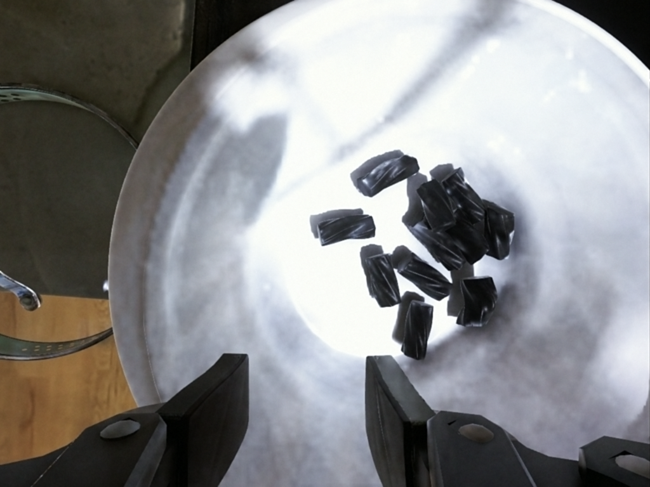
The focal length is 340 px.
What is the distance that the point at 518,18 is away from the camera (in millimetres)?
152

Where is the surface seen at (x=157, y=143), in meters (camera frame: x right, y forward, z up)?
(-0.064, 0.129, 0.038)

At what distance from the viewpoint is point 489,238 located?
26.2 centimetres

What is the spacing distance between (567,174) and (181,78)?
0.315 m

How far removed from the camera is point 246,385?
0.092 metres

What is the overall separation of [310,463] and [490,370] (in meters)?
0.148

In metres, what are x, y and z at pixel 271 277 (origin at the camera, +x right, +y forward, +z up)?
(-0.041, 0.262, -0.026)

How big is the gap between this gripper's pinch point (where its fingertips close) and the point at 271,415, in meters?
0.118

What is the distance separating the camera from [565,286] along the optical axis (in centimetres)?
23.3

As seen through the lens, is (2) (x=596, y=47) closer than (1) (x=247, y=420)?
No

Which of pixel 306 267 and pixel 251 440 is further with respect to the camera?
pixel 306 267

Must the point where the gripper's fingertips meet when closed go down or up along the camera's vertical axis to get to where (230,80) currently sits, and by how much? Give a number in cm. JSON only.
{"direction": "up", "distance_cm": 10.2}

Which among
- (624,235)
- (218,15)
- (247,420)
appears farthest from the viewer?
(218,15)

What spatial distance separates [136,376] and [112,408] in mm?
1314

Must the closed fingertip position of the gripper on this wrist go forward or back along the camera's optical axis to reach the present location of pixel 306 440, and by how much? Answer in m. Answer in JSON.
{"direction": "forward", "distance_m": 0.104}

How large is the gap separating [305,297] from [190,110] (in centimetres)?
17.6

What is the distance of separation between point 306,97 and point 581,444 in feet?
0.801

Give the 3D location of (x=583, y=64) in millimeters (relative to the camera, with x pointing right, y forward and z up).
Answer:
(124, 164, 86)

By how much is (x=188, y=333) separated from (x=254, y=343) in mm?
65

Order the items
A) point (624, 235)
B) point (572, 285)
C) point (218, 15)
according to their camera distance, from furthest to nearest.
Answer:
point (218, 15) → point (572, 285) → point (624, 235)

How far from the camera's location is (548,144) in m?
0.208

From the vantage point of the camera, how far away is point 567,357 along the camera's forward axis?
221 millimetres

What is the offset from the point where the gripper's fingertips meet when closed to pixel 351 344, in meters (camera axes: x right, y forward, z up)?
(0.027, 0.184, -0.042)

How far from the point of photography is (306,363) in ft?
0.859

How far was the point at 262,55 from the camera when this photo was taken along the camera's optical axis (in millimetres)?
130

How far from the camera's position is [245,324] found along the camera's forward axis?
216 mm

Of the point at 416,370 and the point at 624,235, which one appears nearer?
the point at 624,235
